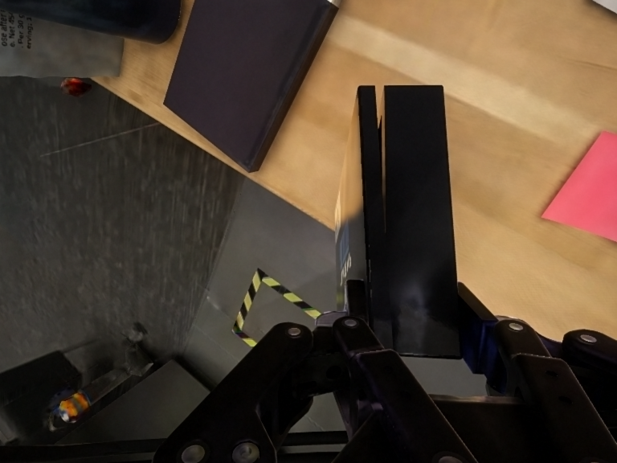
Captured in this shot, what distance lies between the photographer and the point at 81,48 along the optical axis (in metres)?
0.432

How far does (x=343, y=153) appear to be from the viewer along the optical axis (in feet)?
1.234

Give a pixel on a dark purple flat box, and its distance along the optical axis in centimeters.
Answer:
(237, 88), 39.0 centimeters

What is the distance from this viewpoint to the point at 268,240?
1.729 meters

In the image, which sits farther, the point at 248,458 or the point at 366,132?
the point at 366,132

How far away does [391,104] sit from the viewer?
173 mm

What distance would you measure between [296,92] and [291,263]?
135.9 cm

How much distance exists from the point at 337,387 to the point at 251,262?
5.686ft

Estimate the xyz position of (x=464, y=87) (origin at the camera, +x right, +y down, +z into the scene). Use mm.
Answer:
(137, -126, 310)

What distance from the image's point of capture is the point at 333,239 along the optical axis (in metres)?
1.563

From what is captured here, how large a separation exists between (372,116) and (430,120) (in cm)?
2.7

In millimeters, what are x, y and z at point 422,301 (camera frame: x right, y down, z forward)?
(46, 28, 144)

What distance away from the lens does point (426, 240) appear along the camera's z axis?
0.151 meters

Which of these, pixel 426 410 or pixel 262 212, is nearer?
pixel 426 410

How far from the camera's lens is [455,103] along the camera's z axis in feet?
1.038

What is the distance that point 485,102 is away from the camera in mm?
306

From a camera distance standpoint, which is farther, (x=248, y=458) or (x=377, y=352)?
(x=377, y=352)

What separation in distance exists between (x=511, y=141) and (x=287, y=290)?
4.990 feet
